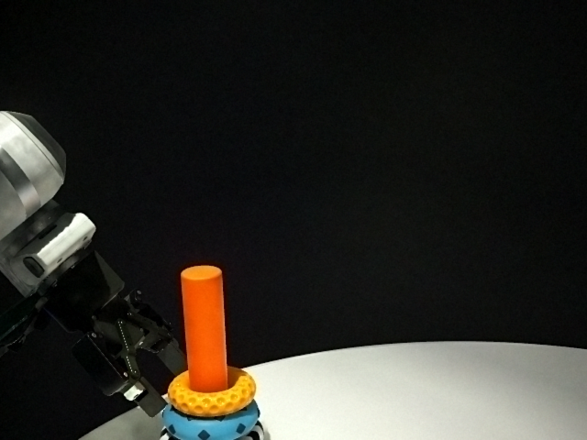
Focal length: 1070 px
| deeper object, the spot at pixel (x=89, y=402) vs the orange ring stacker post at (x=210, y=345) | the spot at pixel (x=89, y=402) |
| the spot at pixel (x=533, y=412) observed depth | 1.2 meters |
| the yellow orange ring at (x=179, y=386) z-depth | 1.1 meters |
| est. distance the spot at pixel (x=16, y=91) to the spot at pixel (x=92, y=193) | 0.3 meters |
